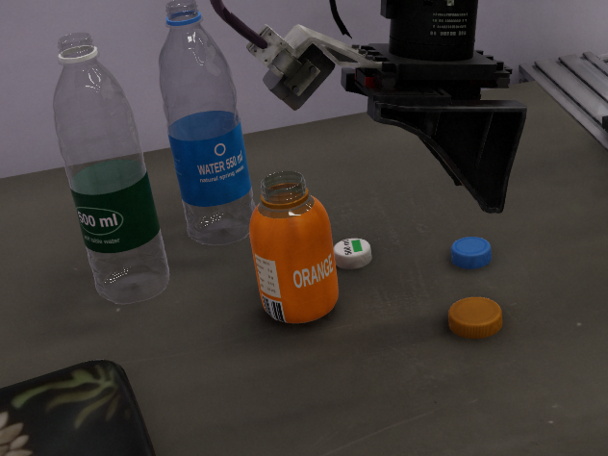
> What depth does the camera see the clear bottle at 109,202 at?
79.6 cm from the camera.
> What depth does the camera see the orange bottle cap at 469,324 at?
74.4 cm from the camera.
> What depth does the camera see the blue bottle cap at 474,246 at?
83.7 cm from the camera.
